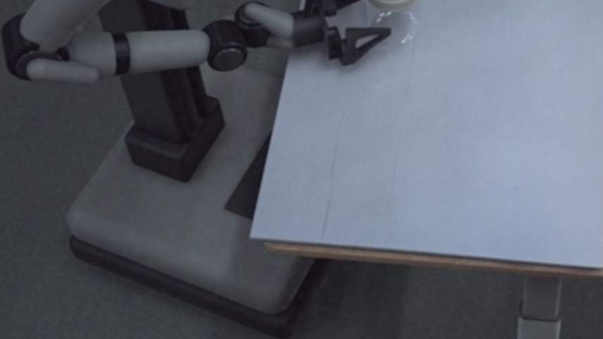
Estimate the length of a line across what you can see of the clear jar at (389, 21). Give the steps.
Real span ~ 8.2 cm
Edges: (368, 23), (421, 20)
Span in pixels = sqrt((421 - 368)**2 + (23 - 20)**2) = 53 px
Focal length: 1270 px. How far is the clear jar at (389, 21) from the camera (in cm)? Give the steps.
Distance = focal length * real span / span in pixels = 1270 * 8.2 / 53 = 196.5 cm
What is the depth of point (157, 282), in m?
2.416
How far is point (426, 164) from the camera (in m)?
1.864
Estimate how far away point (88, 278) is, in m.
2.530
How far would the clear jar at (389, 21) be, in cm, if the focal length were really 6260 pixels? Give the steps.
Distance = focal length * real span / span in pixels = 6260 * 8.2 / 53 = 968.5 cm
